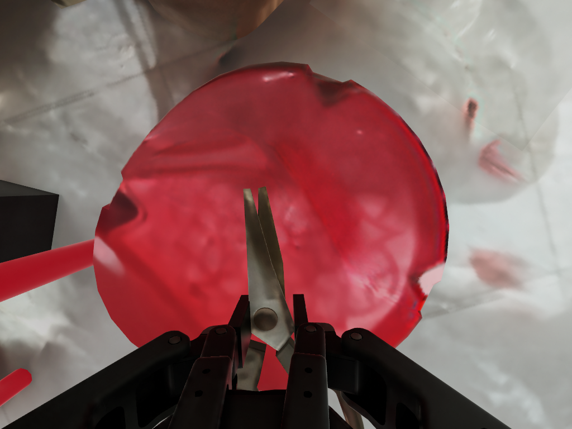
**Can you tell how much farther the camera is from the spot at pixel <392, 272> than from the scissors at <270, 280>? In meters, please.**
approx. 0.106 m

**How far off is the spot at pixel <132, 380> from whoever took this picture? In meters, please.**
approx. 0.084 m

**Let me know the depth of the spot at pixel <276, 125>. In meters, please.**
approx. 0.236 m

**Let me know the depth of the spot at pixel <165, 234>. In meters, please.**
approx. 0.250 m

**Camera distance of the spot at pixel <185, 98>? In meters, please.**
approx. 0.233 m

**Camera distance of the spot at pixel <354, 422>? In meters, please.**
approx. 0.146 m

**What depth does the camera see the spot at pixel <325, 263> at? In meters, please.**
approx. 0.252 m

